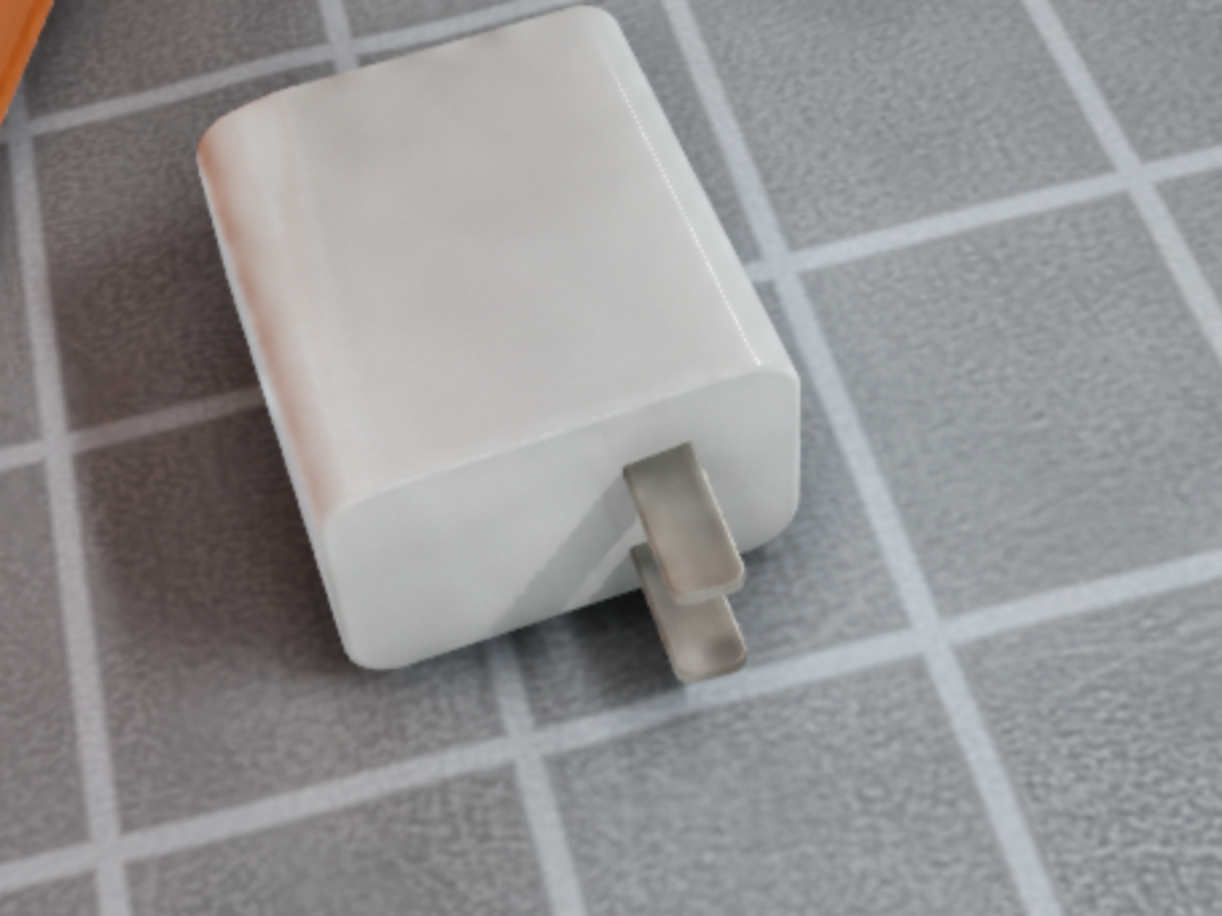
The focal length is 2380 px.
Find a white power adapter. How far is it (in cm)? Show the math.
Pixel: (431, 208)
Edges: (424, 48), (599, 601)
Size in the image = √((599 − 424)² + (601 − 48)²) = 580 px
True size ≈ 5.7 cm
Distance = focal length × true size / size in the image = 2380 × 5.7 / 580 = 23.4 cm
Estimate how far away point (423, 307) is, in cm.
21.5
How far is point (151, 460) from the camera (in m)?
0.244
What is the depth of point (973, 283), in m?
0.246
